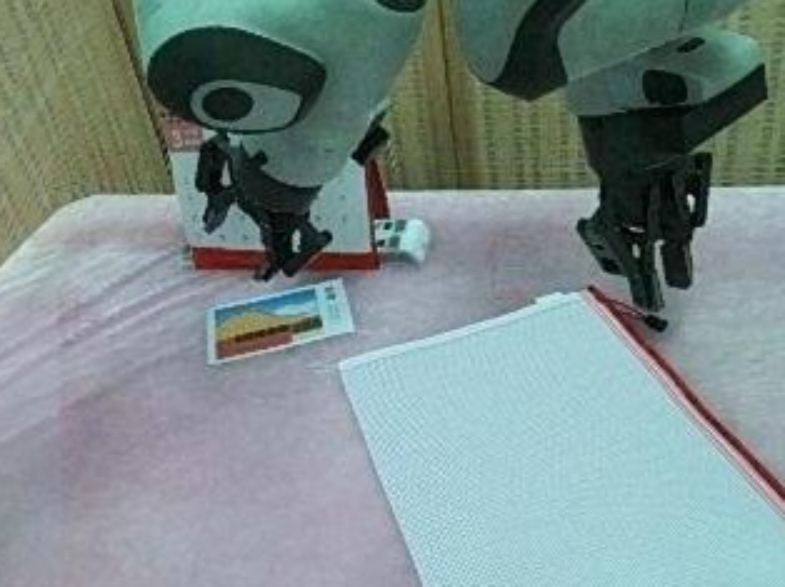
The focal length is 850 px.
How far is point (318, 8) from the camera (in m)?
0.509
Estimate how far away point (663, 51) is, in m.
0.564
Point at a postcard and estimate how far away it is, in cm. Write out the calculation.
Position in the image: (291, 308)
Endpoints: (207, 337), (349, 304)
Span in pixels = √((349 − 207)² + (337 − 304)²) = 146 px
Physical span ≈ 14.2 cm
Depth = focal length × physical span ÷ span in pixels = 850 × 14.2 ÷ 146 = 82.7 cm
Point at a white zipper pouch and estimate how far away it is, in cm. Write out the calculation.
Position in the image: (521, 518)
Endpoints: (408, 549), (724, 427)
Span in pixels = √((724 − 408)² + (549 − 427)²) = 339 px
Physical span ≈ 24.8 cm
Depth = focal length × physical span ÷ span in pixels = 850 × 24.8 ÷ 339 = 62.2 cm
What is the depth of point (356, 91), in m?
0.560
